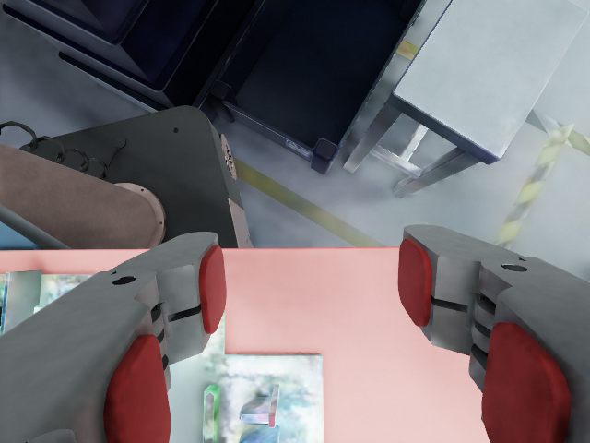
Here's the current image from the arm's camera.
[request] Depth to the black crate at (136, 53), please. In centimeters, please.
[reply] 55.7 cm
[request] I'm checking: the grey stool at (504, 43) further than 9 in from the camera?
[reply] yes
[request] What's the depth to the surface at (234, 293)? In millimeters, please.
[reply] 189 mm
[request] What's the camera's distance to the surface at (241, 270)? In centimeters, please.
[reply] 19.0 cm
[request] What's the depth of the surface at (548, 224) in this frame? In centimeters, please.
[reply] 90.0 cm
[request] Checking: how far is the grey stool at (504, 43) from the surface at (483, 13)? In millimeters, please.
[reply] 68 mm
